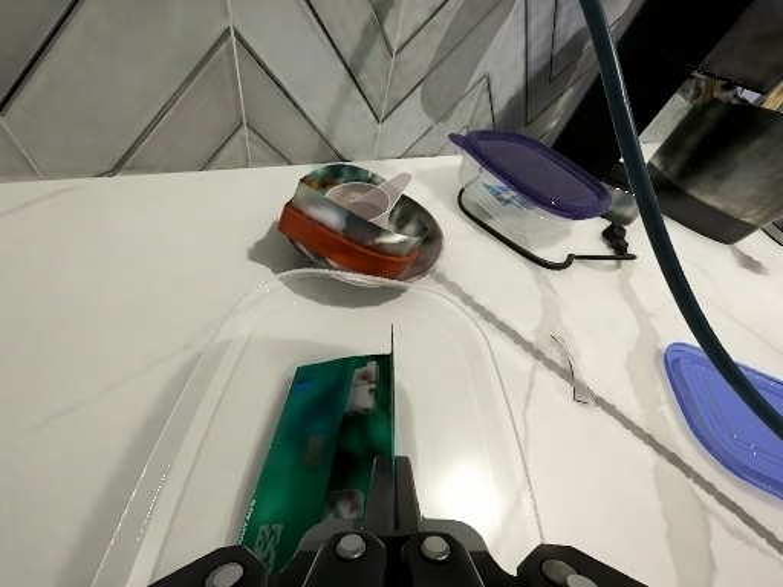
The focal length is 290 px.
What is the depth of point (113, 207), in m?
0.219
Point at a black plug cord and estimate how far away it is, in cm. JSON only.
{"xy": [617, 236], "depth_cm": 36.4}
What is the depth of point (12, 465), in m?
0.118
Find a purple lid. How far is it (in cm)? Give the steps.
Pixel: (554, 178)
Edges: (472, 129), (600, 215)
Apparent span = sqrt((600 - 472)^2 + (215 - 129)^2) = 154 px
True span ≈ 17.1 cm
Distance = focal length * true span / apparent span = 290 * 17.1 / 154 = 32.2 cm
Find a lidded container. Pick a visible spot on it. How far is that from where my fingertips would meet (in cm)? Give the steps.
Where the fingertips would meet: at (392, 489), depth ≈ 9.1 cm
Lidded container: at (491, 199), depth ≈ 32.3 cm
Forward = object depth - fingertip depth = 32.3 - 9.1 = 23.2 cm
Right of the fingertips ≈ 11.2 cm
Down from the fingertips ≈ -16.8 cm
Distance = sqrt(forward^2 + right^2 + down^2) = sqrt(23.2^2 + 11.2^2 + (-16.8)^2) = 30.8 cm
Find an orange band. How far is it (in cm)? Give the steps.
Pixel: (357, 243)
Edges: (296, 188), (417, 249)
Apparent span = sqrt((417 - 296)^2 + (249 - 188)^2) = 136 px
True span ≈ 9.3 cm
Distance = focal length * true span / apparent span = 290 * 9.3 / 136 = 19.8 cm
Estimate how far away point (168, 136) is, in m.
0.241
